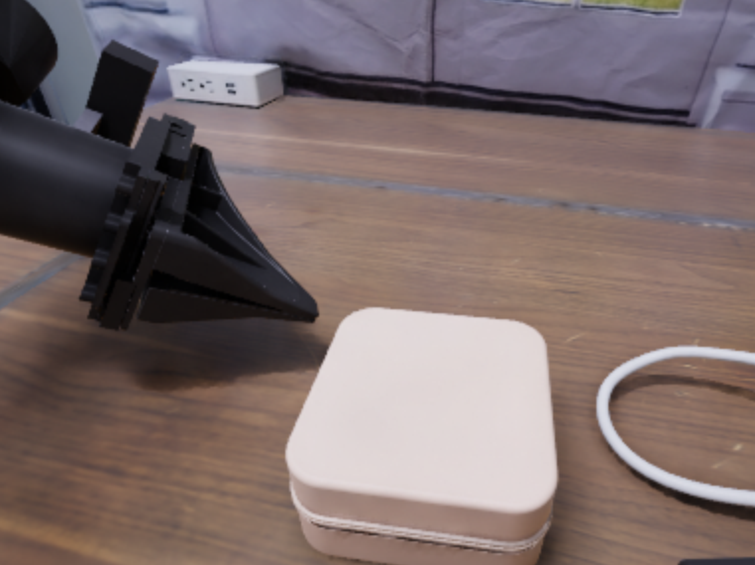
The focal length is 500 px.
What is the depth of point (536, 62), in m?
0.645
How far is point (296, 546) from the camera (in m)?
0.197
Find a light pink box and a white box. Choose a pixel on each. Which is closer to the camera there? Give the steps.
Light pink box: pixel (407, 425), depth ≈ 18.6 cm
White box: pixel (213, 78), depth ≈ 68.4 cm
Depths: 18.6 < 68.4
Answer: light pink box
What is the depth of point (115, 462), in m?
0.227
